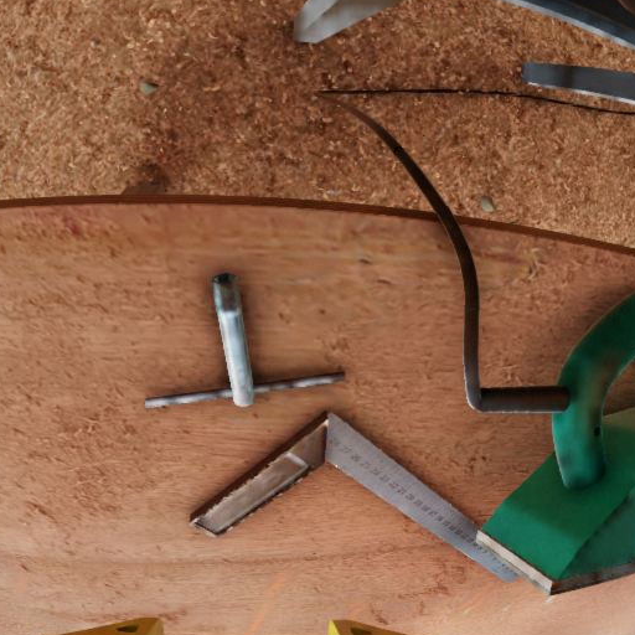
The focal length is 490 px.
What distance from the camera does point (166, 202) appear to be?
212 millimetres

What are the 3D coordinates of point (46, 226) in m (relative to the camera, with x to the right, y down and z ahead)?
(-0.128, -0.046, 0.206)

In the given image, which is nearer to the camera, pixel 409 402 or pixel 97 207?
pixel 97 207

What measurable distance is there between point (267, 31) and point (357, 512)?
0.794 meters

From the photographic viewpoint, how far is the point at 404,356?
26.7 centimetres

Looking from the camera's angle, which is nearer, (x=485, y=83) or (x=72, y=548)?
(x=72, y=548)

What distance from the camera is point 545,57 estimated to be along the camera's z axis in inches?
33.33

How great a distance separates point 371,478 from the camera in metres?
0.302

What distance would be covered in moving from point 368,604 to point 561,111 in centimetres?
99.2

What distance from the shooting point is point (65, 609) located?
35.3cm

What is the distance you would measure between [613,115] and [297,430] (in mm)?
1071

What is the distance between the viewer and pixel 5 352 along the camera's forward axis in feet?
0.773

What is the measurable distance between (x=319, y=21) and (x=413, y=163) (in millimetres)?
360

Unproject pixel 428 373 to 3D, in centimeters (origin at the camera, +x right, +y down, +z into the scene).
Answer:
(6.4, 3.1, 27.4)

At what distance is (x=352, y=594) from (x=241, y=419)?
222 mm

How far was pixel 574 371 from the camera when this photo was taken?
9.00 inches

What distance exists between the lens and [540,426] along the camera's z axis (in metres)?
0.308

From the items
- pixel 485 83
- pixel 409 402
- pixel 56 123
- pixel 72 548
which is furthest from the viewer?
pixel 485 83

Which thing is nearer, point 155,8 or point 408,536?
point 408,536

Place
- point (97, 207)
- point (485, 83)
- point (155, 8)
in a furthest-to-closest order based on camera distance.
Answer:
1. point (485, 83)
2. point (155, 8)
3. point (97, 207)

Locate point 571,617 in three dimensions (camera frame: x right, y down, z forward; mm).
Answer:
(331, 360, 476)

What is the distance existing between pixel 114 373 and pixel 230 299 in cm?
8.4

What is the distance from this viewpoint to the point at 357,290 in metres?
0.244
